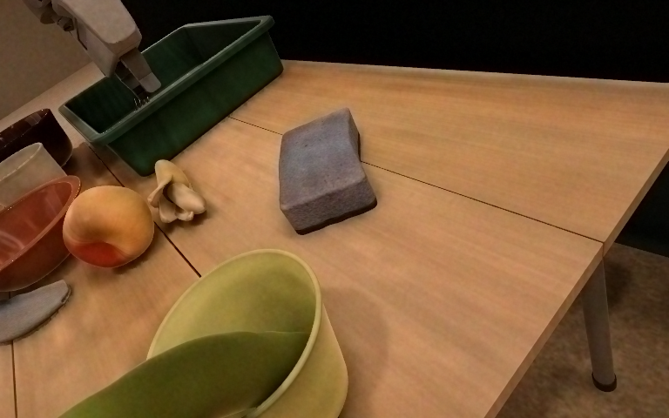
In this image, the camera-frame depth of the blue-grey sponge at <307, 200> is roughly 26.8 cm.
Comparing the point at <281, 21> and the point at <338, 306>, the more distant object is the point at <281, 21>.
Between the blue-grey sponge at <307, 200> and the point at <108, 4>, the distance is 30.8 cm.
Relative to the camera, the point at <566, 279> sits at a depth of 19.0 cm.
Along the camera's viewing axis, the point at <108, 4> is 38.7 cm out.
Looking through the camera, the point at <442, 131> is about 31.2 cm away.
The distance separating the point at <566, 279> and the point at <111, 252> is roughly 33.6 cm.
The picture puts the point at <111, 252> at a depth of 33.3 cm.
